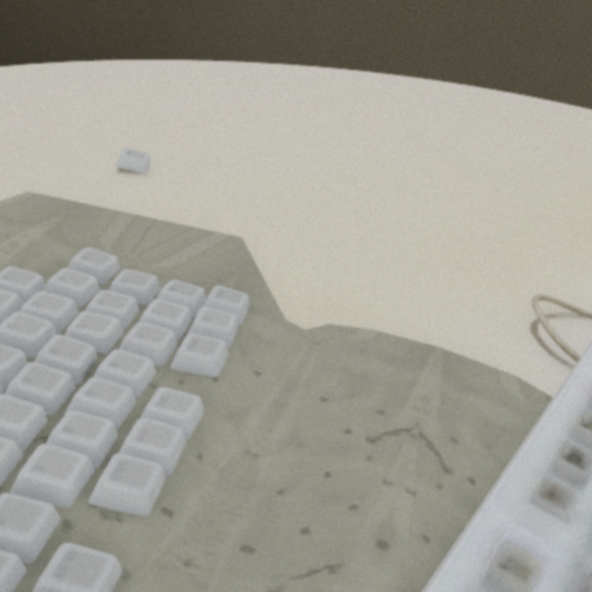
the spot at 34,504 depth (from camera) - 206mm
additional distance the spot at 44,290 beyond the spot at 239,555 - 100mm
camera-nearest of the spot at 505,531 and the spot at 280,358 - The spot at 505,531
straight-line distance the spot at 472,580 to the spot at 505,531 - 21mm
the spot at 472,580 observed depth - 175mm
